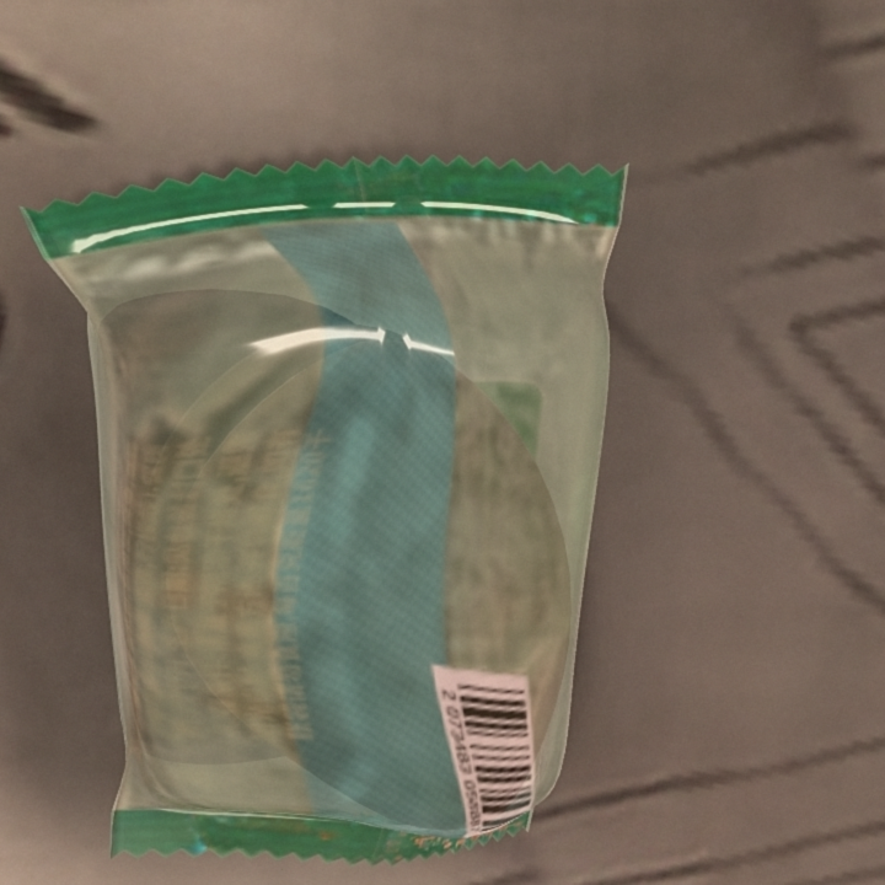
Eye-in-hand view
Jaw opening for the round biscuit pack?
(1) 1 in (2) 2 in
2
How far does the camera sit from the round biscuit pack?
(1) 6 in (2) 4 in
1
